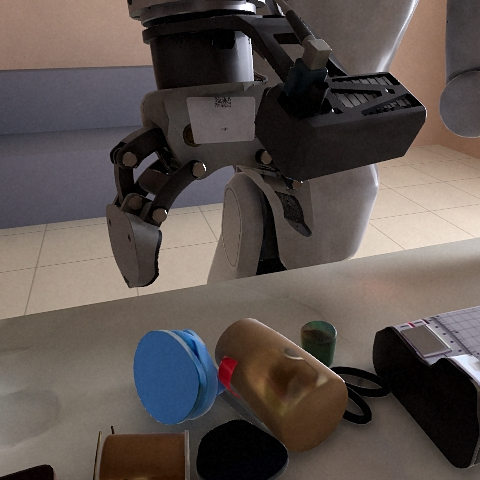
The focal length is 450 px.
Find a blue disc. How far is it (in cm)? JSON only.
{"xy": [187, 371], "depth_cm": 36.7}
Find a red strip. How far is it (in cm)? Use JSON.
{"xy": [226, 366], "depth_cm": 38.8}
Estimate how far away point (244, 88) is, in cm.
25.5
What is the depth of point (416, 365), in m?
0.372
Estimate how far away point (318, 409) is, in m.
0.350
